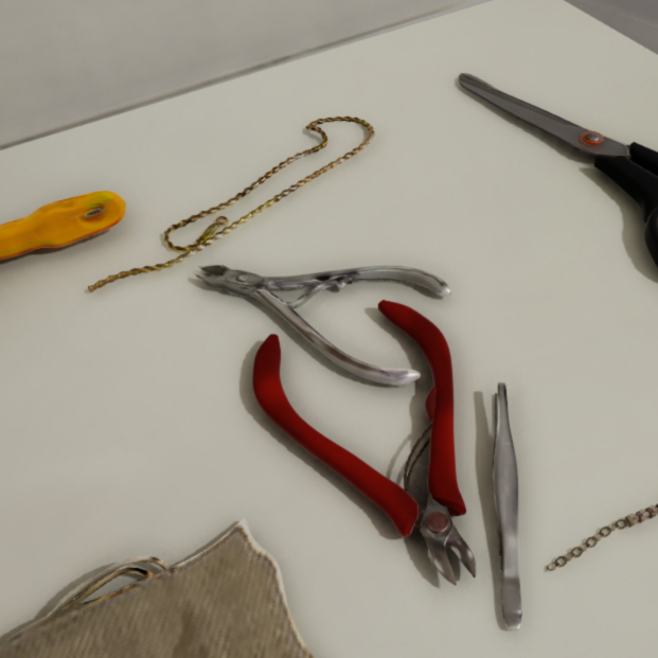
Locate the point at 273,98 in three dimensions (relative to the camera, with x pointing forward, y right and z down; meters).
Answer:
(0.422, -0.032, -0.132)

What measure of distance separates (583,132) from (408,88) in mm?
103

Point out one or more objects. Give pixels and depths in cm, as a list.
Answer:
- gold rope chain [211,228]: 34.5 cm
- silver nipper pliers [337,279]: 31.8 cm
- red handled pliers [434,514]: 24.1 cm
- silver tweezers [508,491]: 25.0 cm

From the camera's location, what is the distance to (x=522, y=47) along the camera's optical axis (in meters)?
0.455

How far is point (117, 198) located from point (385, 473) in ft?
0.593

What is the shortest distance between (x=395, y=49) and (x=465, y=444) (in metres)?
0.285

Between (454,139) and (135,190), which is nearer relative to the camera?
(135,190)

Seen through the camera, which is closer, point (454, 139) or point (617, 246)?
point (617, 246)

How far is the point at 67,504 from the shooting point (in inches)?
10.03

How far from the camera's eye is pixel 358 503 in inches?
9.98

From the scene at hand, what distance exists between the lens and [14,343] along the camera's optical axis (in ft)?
0.997

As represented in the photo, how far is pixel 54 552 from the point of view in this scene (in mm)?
243

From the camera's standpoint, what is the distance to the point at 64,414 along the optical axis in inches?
11.02

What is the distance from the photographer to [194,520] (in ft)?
0.821

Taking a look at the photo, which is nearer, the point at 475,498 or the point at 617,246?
the point at 475,498

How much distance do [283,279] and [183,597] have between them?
140mm

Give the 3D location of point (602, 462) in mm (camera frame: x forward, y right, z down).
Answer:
(263, 98, 48)

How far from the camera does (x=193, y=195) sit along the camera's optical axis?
1.200 ft
